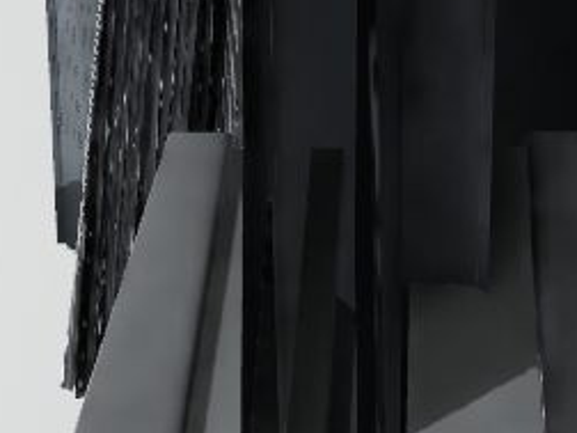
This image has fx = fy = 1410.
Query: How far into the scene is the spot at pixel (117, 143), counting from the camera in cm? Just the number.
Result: 56.8
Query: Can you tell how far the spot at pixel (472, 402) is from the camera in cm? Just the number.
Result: 7.8
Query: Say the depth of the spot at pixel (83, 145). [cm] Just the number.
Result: 90.4
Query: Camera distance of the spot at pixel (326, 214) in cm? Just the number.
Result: 9.0
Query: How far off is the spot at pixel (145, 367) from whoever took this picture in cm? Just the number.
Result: 8.1
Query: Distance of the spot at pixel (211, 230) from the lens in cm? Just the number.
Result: 8.9
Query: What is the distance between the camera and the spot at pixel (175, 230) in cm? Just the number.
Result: 8.9
